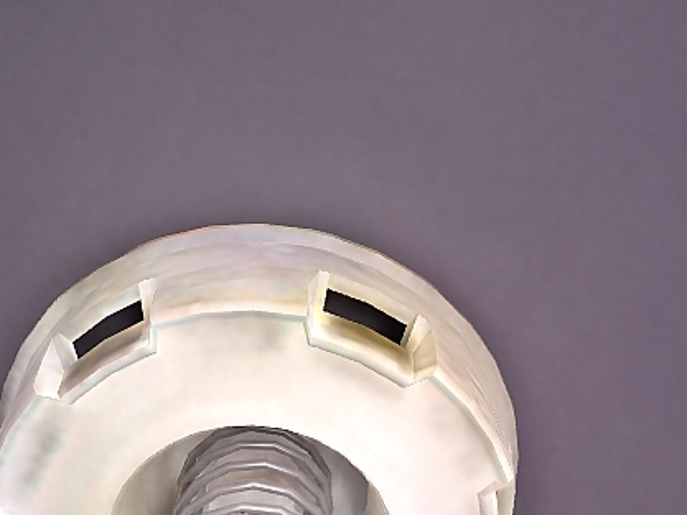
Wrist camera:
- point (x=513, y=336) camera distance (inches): 6.0
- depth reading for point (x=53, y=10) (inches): 5.4
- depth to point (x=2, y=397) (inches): 6.0
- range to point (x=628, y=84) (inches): 5.5
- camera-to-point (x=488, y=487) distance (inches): 5.5
